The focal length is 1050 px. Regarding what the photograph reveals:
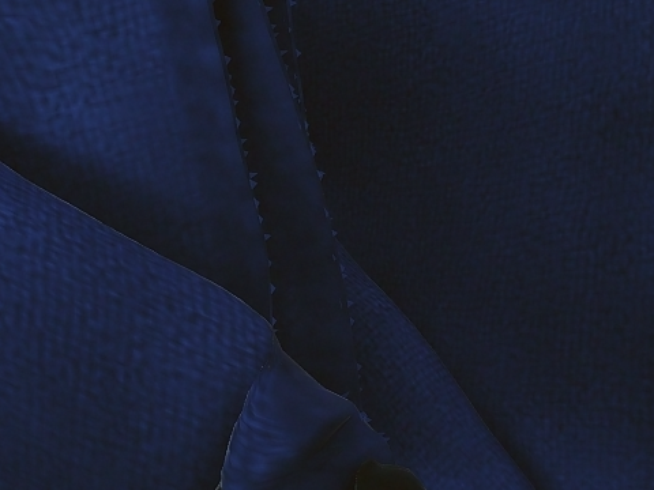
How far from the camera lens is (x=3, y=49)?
122 mm

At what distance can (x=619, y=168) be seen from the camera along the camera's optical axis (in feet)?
0.48

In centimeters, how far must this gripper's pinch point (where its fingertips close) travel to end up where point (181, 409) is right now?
2.2

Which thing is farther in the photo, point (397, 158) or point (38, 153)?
point (397, 158)

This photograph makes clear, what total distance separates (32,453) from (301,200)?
0.04m

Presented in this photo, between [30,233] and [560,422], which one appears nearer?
[30,233]

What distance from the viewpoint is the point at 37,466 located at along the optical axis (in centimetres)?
11.3

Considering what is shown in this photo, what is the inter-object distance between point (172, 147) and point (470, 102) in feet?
0.18

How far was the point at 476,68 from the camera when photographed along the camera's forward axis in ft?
0.52

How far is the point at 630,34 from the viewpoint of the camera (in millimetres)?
142

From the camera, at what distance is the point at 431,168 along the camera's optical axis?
6.55 inches

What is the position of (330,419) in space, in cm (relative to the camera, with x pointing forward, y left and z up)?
(10.8, 0.0, -1.8)

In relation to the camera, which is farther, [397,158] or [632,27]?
[397,158]

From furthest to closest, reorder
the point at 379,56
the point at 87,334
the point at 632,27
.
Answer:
the point at 379,56
the point at 632,27
the point at 87,334

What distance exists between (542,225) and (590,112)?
0.058 ft

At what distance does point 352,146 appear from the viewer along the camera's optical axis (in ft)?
0.58

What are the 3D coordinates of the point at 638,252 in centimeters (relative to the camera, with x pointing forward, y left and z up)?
(14.4, -4.3, -0.1)

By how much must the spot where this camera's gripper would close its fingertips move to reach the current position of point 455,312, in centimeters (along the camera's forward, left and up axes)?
(4.7, -2.1, 2.2)

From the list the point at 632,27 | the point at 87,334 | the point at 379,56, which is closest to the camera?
the point at 87,334

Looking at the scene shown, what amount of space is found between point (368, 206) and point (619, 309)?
0.05 m

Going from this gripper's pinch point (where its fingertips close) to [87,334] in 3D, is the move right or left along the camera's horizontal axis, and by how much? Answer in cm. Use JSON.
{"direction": "left", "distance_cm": 2.5}

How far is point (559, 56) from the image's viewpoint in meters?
0.15

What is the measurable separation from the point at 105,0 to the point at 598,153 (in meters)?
0.07

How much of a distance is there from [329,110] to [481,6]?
0.111 feet

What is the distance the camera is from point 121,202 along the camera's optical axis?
125 millimetres

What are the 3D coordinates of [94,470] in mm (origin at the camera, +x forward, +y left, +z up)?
(112, 25, -24)
